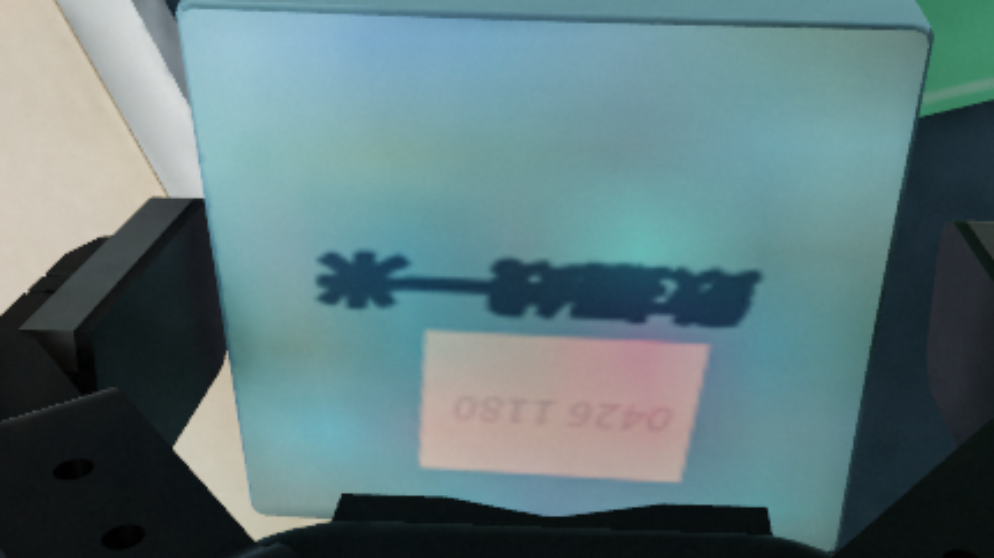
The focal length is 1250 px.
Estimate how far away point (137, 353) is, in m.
0.123
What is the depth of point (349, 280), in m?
0.139
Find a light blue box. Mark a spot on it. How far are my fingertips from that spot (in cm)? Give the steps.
Where the fingertips would meet: pixel (579, 263), depth ≈ 15.6 cm
Light blue box: pixel (416, 164), depth ≈ 13.1 cm
Ahead = object depth − fingertip depth = 13.1 − 15.6 = -2.5 cm
Right of the fingertips ≈ -1.7 cm
Down from the fingertips ≈ -1.3 cm
Total distance = √(ahead² + right² + down²) = √((-2.5)² + (-1.7)² + (-1.3)²) = 3.3 cm
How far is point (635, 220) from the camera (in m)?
0.132
